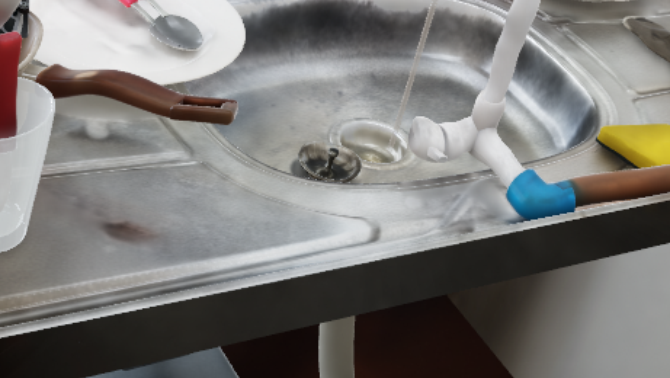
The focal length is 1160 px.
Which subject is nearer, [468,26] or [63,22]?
[63,22]

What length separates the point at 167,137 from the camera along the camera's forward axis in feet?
3.310

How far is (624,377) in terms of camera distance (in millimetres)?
1903

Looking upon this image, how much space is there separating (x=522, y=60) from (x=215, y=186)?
0.495 meters

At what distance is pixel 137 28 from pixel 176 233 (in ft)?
1.010

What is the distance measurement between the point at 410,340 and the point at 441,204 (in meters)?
1.237

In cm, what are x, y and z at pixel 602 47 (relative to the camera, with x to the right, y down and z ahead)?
(30.2, -16.0, 130.7)

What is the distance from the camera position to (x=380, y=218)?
3.192 ft

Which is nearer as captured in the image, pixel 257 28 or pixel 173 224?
pixel 173 224

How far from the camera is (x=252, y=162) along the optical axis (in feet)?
3.327

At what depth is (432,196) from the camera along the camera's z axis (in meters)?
1.018

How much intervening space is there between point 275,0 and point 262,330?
51.1 cm

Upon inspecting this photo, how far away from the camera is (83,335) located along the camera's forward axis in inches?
32.38

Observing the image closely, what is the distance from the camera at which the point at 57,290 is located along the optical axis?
83.1 cm

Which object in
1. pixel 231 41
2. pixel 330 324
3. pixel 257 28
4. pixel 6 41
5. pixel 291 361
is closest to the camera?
pixel 6 41

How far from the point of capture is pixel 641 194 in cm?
101.5

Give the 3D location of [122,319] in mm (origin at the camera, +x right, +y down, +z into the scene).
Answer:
(-155, 95, 843)

